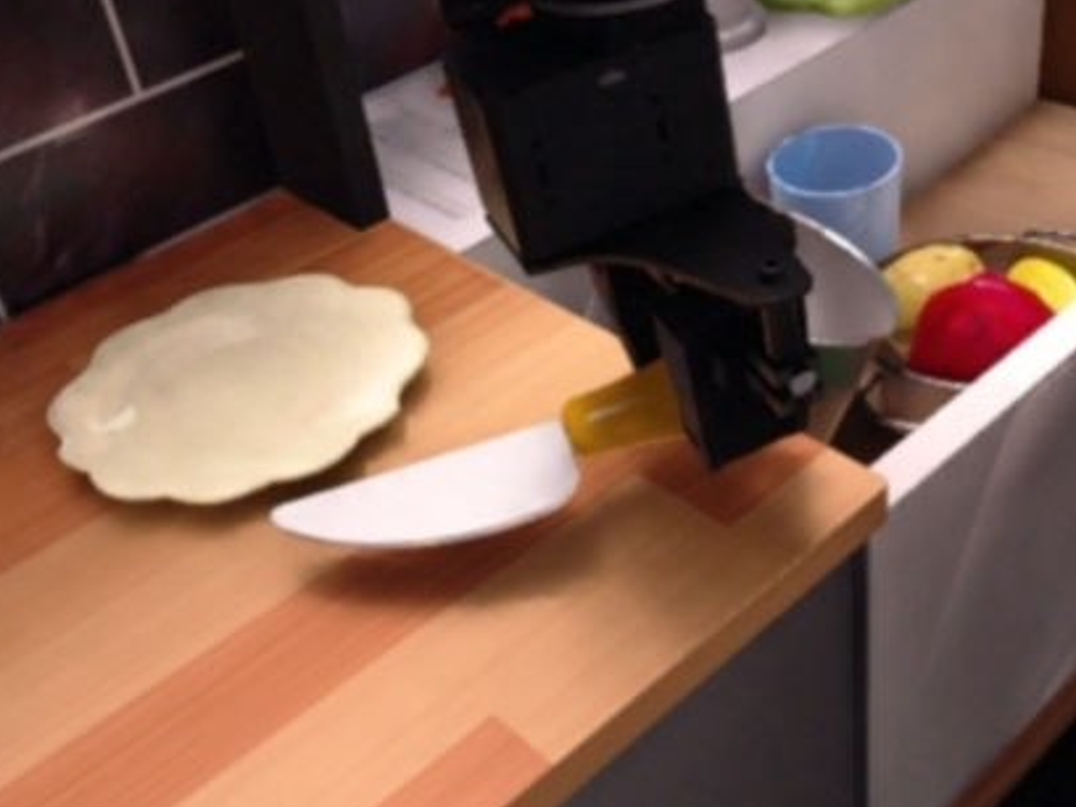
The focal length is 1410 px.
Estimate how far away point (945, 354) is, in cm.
44.4
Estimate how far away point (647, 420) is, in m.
0.307
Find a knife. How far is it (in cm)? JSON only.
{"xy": [439, 497], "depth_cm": 30.4}
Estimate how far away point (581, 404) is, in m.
0.312
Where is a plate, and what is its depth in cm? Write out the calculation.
Pixel: (283, 386)
Opposite edges: (63, 444), (421, 330)
Span in the image = √((421 − 63)² + (444 − 330)²) = 376 px
Actual span ≈ 9.4 cm
Distance from the camera = focal length × actual span ÷ span in the image = 1410 × 9.4 ÷ 376 = 35.2 cm
